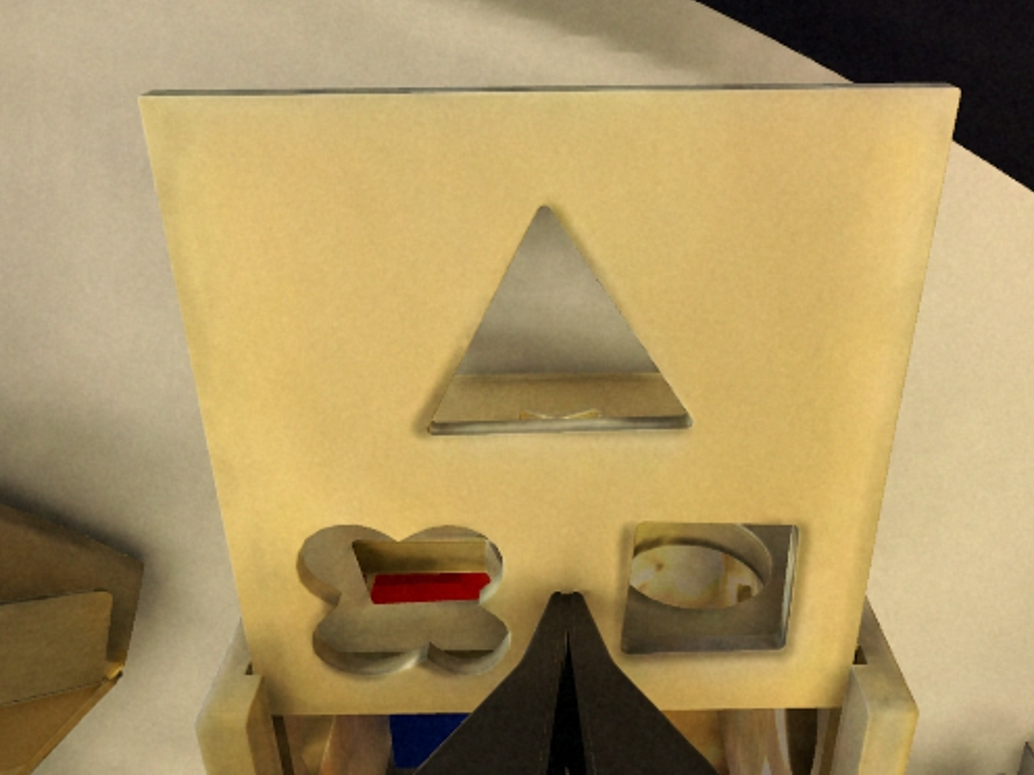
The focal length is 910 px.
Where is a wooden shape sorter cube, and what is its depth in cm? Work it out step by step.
Location: (741, 263)
Opposite edges: (204, 429), (895, 429)
Size in pixels = 895 - 204 = 691 px
True size: about 12.2 cm
Depth = focal length * true size / size in pixels = 910 * 12.2 / 691 = 16.1 cm
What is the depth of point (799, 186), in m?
0.141
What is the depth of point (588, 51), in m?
0.256
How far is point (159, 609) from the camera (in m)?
0.343
